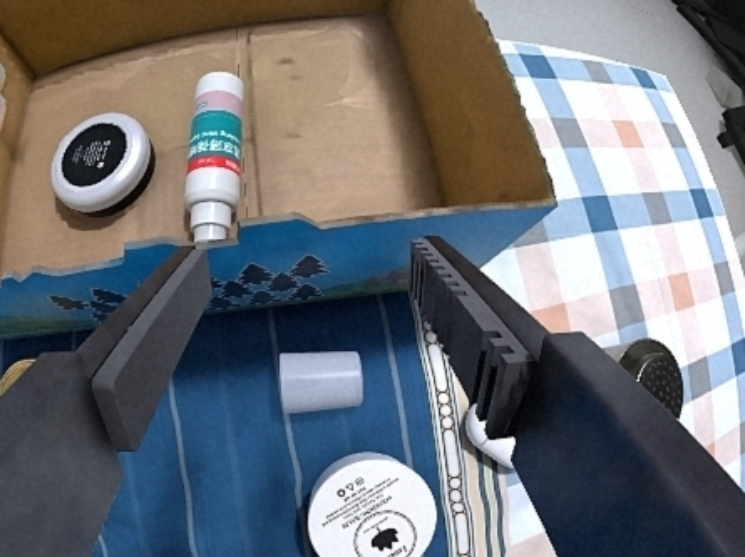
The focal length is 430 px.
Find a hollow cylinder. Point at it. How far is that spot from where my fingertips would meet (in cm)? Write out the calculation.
Where the fingertips would meet: at (310, 266), depth ≈ 9.7 cm
Hollow cylinder: at (310, 372), depth ≈ 22.6 cm
Ahead = object depth - fingertip depth = 22.6 - 9.7 = 12.9 cm
Right of the fingertips ≈ -0.1 cm
Down from the fingertips ≈ 4.2 cm
Distance = sqrt(ahead^2 + right^2 + down^2) = sqrt(12.9^2 + (-0.1)^2 + 4.2^2) = 13.6 cm
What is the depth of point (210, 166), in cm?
23.8
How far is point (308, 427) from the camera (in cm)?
25.1
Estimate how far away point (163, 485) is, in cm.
24.3
